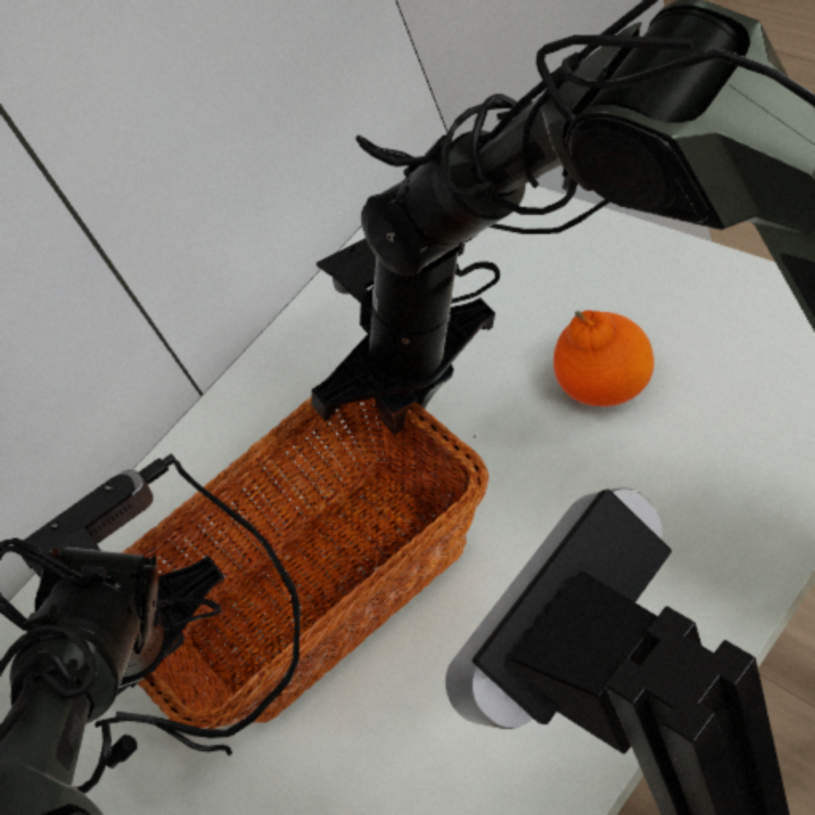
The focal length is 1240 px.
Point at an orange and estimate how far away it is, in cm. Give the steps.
Pixel: (586, 357)
Endpoints: (553, 358), (654, 358)
Size in the image = 654 - 553 = 101 px
True size: about 8.4 cm
Depth = focal length * true size / size in the image = 1240 * 8.4 / 101 = 103.1 cm
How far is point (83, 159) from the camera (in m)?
1.046
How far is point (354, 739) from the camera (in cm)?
95.4
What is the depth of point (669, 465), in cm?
101.7
